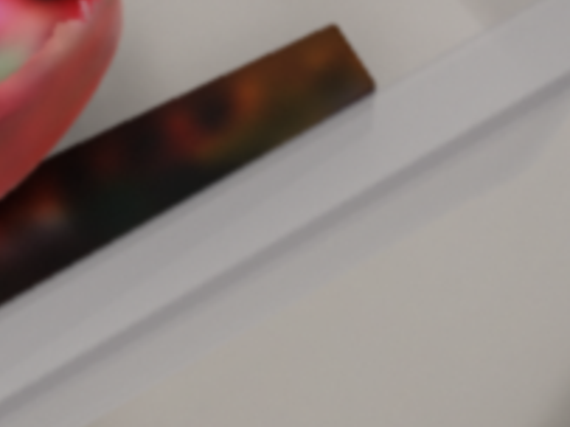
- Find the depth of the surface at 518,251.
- 586 millimeters
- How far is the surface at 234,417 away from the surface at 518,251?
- 57 millimeters
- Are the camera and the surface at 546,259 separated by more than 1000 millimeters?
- No
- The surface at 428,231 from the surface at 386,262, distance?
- 9 millimeters
